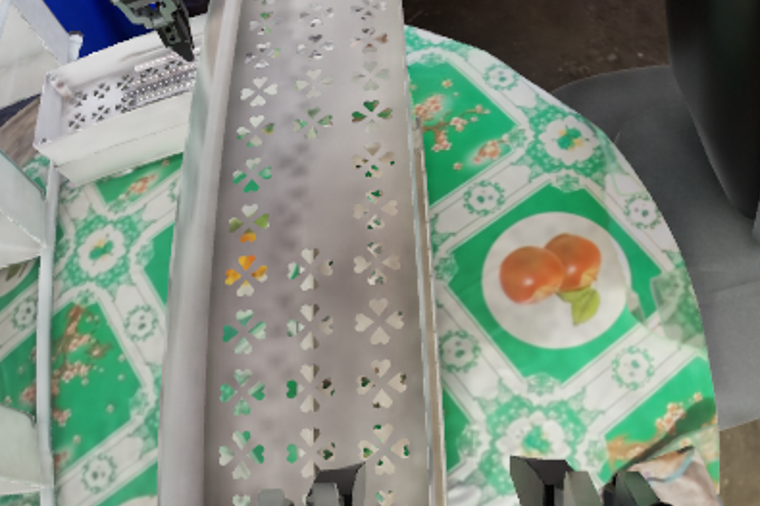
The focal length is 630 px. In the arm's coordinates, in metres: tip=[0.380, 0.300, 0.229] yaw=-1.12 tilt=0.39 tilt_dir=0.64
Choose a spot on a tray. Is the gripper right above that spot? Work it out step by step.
Tray: pixel (135, 124)
Going straight down, the gripper lands at: (449, 498)
Gap right in the picture ≈ -0.248 m
Gap up in the picture ≈ 0.314 m
Picture right, in the arm's axes = (cos(yaw), sin(yaw)) = (cos(-1.12), sin(-1.12)) = (0.436, -0.900)
Picture up, in the arm's axes = (-sin(yaw), cos(yaw)) = (0.900, 0.436)
Move = gap right × picture right + gap up × picture up = -0.248 × (0.436, -0.900) + 0.314 × (0.900, 0.436) = (0.174, 0.360) m
Goal = tip + move = (0.380, 0.300) + (0.174, 0.360) = (0.554, 0.660) m
Length of the move = √(0.174² + 0.360²) = 0.400 m
Lined up (within 0.02 m)? 0.400 ≥ 0.02, so no
